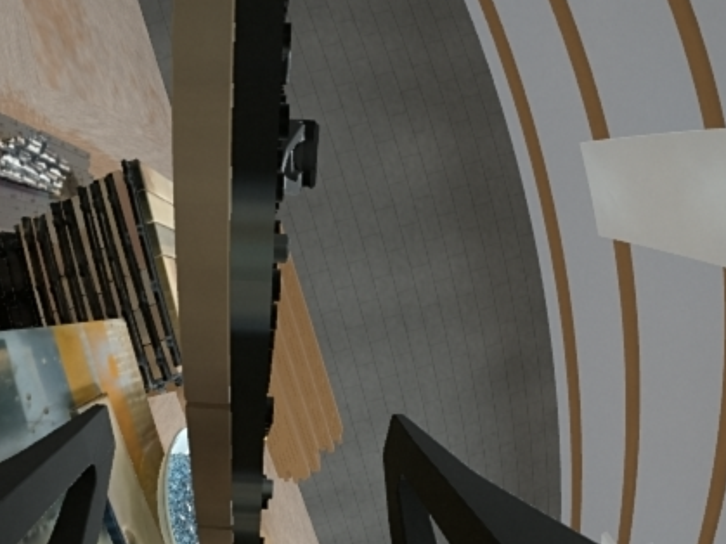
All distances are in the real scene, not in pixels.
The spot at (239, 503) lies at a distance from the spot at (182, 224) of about 8.7 cm.
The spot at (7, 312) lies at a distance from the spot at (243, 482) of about 66.9 cm.
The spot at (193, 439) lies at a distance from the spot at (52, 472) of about 5.2 cm.
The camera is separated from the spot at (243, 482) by 12.7 cm.
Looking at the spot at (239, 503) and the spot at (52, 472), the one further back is the spot at (239, 503).
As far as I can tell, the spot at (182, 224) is 9.5 cm from the camera.
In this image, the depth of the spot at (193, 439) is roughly 11.8 cm.
